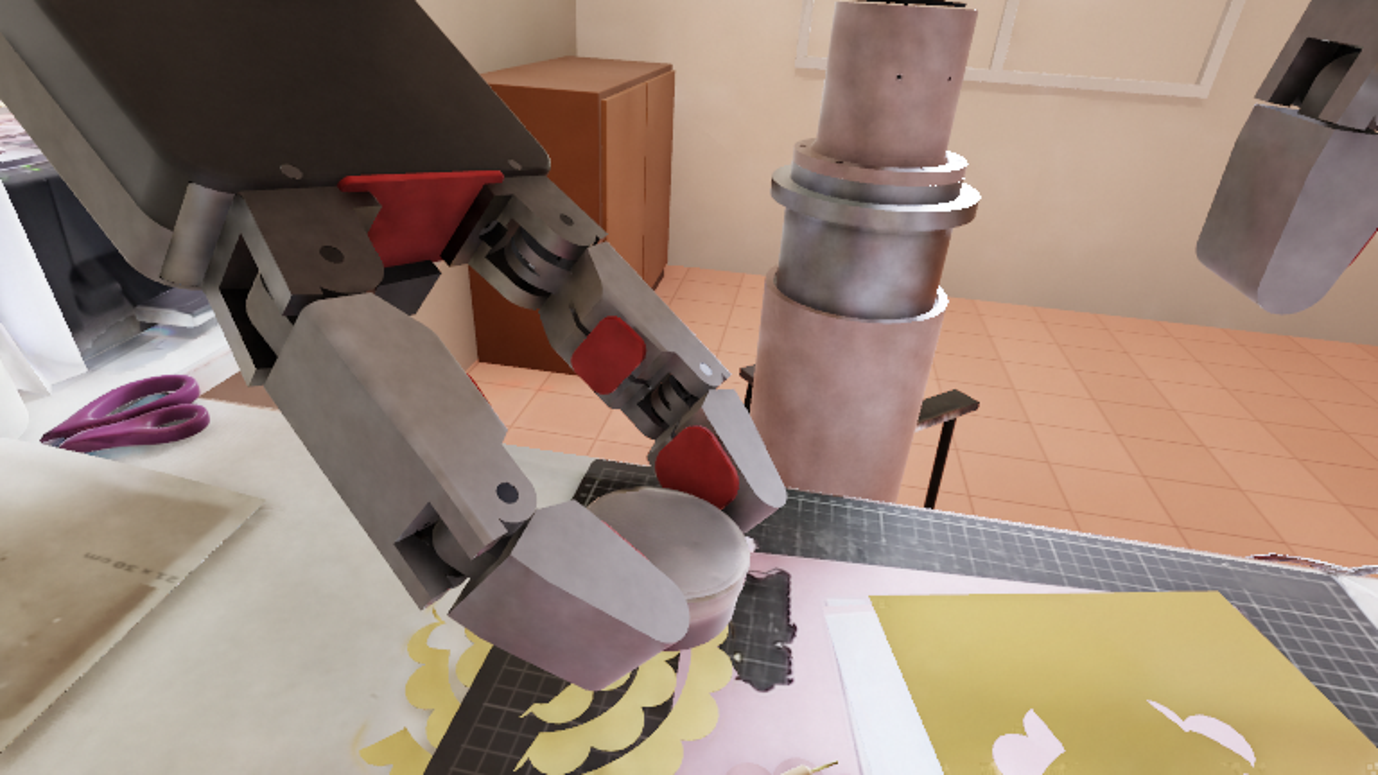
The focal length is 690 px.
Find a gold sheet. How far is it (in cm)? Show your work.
Location: (1050, 673)
Edge pixels: (904, 683), (1311, 683)
Span in pixels = 1311 - 904 = 407 px
Physical span ≈ 20.4 cm
Distance from the camera = focal length · physical span / span in pixels = 690 · 20.4 / 407 = 34.6 cm
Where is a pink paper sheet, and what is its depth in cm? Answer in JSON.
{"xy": [802, 711], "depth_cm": 31.5}
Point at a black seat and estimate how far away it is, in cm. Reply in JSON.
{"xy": [957, 400], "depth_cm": 124.9}
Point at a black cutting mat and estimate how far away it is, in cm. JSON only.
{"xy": [1326, 634], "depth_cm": 37.5}
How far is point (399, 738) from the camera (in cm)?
29.8
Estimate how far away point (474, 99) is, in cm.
27.0
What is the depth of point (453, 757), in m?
0.289
